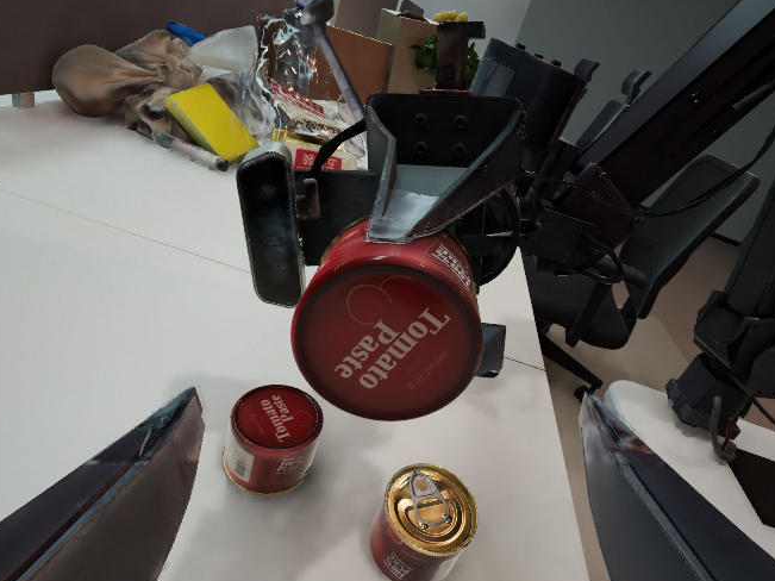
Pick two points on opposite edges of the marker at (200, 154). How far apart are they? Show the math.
Physical span ≈ 10.6 cm
Edge pixels: (156, 134), (229, 167)
Apparent span = √((229 - 156)² + (167 - 134)²) = 80 px
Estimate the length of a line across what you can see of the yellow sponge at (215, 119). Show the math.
Physical span ≈ 7.4 cm
Edge pixels: (191, 140), (229, 107)
Apparent span = √((229 - 191)² + (140 - 107)²) = 50 px
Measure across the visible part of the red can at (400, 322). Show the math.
Physical span ≈ 4.9 cm
Edge pixels: (297, 304), (484, 337)
Apparent span = √((484 - 297)² + (337 - 304)²) = 190 px
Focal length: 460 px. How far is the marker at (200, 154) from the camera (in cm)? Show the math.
Depth = focal length · physical span / apparent span = 460 · 10.6 / 80 = 61.0 cm
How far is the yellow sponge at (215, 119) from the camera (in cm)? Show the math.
Depth = focal length · physical span / apparent span = 460 · 7.4 / 50 = 68.1 cm
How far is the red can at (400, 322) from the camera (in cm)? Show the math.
Depth = focal length · physical span / apparent span = 460 · 4.9 / 190 = 11.9 cm
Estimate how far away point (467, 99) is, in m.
0.17
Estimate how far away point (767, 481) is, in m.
0.44
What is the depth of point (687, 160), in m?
0.30
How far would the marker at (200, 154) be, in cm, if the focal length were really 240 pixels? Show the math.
Depth = focal length · physical span / apparent span = 240 · 10.6 / 80 = 31.8 cm
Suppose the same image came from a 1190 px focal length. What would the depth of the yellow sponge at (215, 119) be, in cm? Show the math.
Depth = focal length · physical span / apparent span = 1190 · 7.4 / 50 = 176.1 cm
